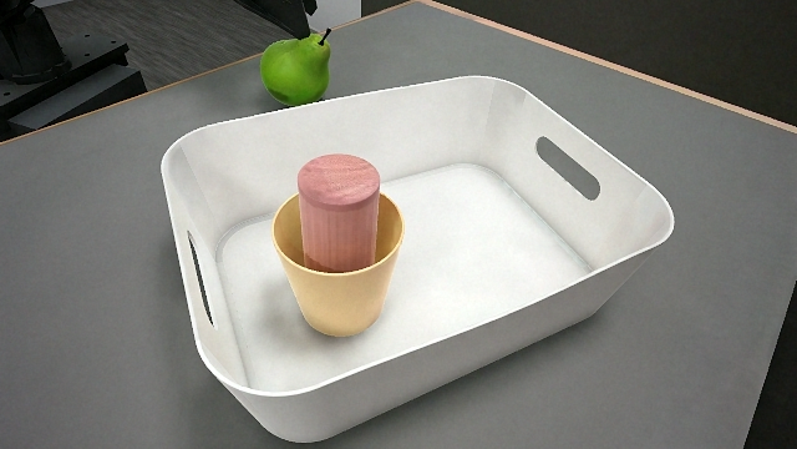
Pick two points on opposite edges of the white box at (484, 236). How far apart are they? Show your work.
True span ≈ 29.2 cm
Edges: (186, 298), (664, 199)
Apparent span = √((664 - 186)² + (298 - 199)²) = 488 px
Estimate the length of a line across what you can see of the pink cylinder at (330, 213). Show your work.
True span ≈ 4.2 cm
Edges: (300, 213), (378, 213)
Apparent span = 378 - 300 = 78 px
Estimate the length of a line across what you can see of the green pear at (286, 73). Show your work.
True span ≈ 6.9 cm
Edges: (262, 80), (328, 63)
Apparent span = √((328 - 262)² + (80 - 63)²) = 68 px
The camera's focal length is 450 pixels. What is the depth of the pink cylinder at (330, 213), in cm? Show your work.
Depth = focal length · true span / apparent span = 450 · 4.2 / 78 = 24.2 cm
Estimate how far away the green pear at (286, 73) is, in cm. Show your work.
Depth = focal length · true span / apparent span = 450 · 6.9 / 68 = 45.7 cm
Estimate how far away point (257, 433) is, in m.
0.25
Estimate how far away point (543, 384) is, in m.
0.28
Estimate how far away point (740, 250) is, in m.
0.38
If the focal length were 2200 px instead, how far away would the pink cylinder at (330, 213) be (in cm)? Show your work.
Depth = focal length · true span / apparent span = 2200 · 4.2 / 78 = 118.5 cm
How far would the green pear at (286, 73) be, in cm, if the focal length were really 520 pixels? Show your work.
Depth = focal length · true span / apparent span = 520 · 6.9 / 68 = 52.8 cm
